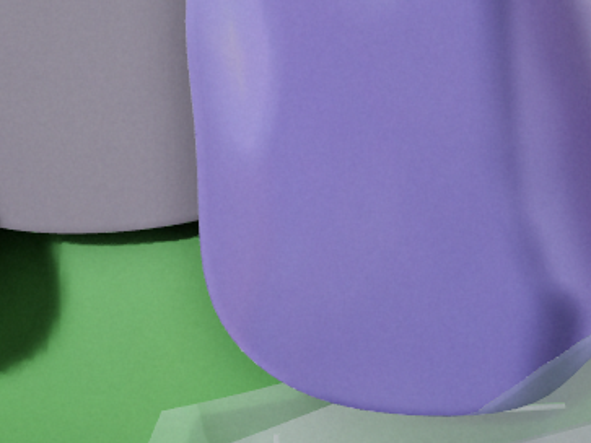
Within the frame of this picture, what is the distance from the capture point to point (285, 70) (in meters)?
0.138

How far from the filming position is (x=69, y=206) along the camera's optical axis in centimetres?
15.3

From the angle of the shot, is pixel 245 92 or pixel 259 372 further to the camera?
pixel 259 372

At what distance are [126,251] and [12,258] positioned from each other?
0.062ft

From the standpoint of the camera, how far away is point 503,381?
14.7cm

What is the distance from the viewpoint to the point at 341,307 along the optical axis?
0.145m

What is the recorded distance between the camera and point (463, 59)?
0.452 feet

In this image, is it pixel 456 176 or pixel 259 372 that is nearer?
pixel 456 176

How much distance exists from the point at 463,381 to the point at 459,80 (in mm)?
45

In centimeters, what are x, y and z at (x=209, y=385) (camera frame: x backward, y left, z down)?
(-16.5, 1.5, 2.8)

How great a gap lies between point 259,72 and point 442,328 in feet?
0.152

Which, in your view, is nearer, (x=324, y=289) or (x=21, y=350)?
(x=324, y=289)

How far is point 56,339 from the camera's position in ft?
0.543

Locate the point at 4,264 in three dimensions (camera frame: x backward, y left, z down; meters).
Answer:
(-0.164, 0.048, 0.007)

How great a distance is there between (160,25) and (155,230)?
0.034 m

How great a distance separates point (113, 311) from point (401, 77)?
2.49 inches

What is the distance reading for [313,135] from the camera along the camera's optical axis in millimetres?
141

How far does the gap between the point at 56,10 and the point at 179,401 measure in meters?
0.066

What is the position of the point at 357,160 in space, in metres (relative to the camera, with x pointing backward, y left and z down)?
(-0.142, -0.009, -0.009)

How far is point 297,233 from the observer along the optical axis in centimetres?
14.3

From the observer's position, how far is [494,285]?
0.478 ft
